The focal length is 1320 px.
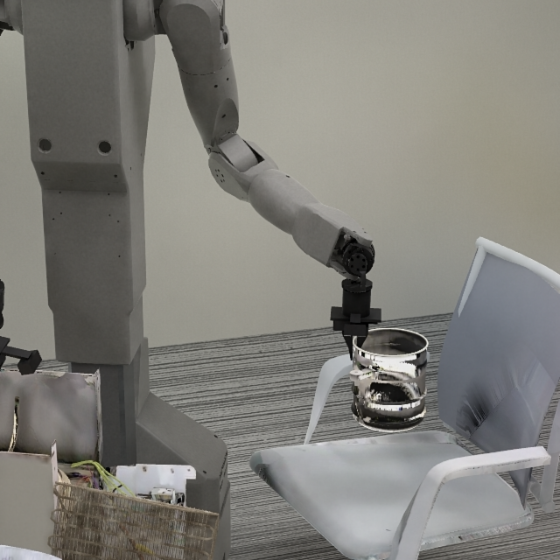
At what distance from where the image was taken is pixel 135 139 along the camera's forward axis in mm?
2734

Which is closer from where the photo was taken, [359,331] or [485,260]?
[359,331]

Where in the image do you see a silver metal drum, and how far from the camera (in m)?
[395, 395], 2.651 m

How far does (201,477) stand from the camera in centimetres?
311.4

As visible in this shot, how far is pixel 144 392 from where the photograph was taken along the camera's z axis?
3.214 metres

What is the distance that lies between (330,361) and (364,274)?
53.6 cm

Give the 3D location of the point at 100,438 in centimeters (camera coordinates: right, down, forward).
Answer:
(-33.5, 29.6, 246.4)

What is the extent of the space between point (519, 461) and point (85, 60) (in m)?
1.158

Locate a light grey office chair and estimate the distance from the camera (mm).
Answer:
[500,346], 2941 mm

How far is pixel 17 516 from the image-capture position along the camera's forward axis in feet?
7.208

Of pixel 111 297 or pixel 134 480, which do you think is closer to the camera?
pixel 134 480

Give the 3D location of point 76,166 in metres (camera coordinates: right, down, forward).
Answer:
(-0.405, -0.225, 2.631)

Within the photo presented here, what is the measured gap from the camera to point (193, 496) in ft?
10.265

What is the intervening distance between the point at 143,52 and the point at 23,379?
762mm

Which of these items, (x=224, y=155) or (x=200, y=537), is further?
(x=224, y=155)

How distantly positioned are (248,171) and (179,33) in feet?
1.172

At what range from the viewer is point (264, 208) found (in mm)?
2767

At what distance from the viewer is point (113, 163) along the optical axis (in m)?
2.613

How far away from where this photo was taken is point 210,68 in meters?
2.679
